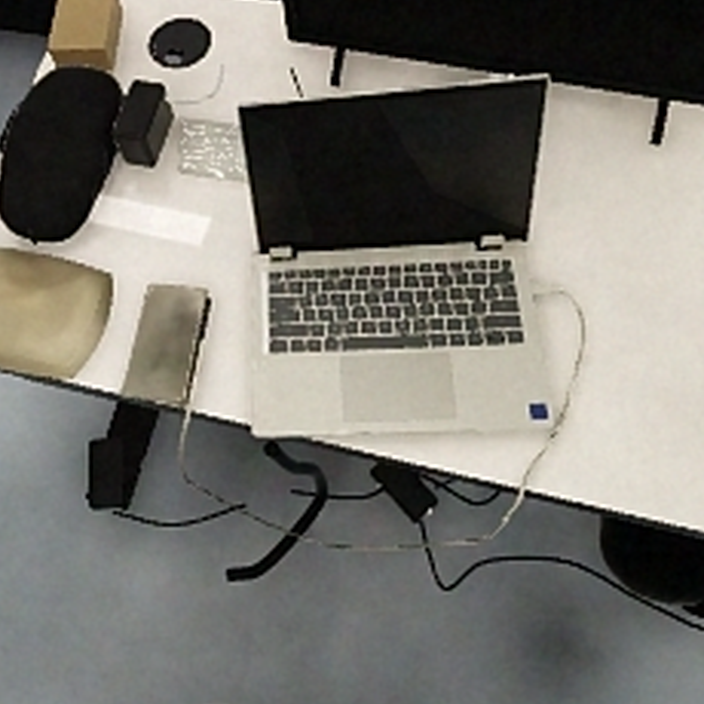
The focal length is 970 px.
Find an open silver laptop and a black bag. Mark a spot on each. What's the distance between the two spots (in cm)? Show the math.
Open silver laptop: pixel (393, 316), depth ≈ 109.4 cm
Black bag: pixel (78, 154), depth ≈ 119.5 cm
Difference in the image plane ≈ 42.0 cm
Depth difference = 119.5 - 109.4 = 10.1 cm
Straight-line distance = √(difference in the image plane² + depth difference²) = √(42.0² + 10.1²) = 43.2 cm
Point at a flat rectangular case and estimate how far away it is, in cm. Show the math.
Position in the image: (166, 347)
Edge pixels: (153, 400), (181, 285)
Apparent size = √((181 - 153)² + (400 - 285)²) = 118 px
Physical size ≈ 14.2 cm
Distance from the camera = focal length · physical size / apparent size = 970 · 14.2 / 118 = 116.7 cm
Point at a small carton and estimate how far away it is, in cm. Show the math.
Position in the image: (93, 10)
Edge pixels: (52, 23), (118, 31)
Apparent size = √((118 - 52)² + (31 - 23)²) = 66 px
Physical size ≈ 9.1 cm
Distance from the camera = focal length · physical size / apparent size = 970 · 9.1 / 66 = 133.7 cm
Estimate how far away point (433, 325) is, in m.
1.082
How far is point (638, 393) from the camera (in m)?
1.032
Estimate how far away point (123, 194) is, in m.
1.244
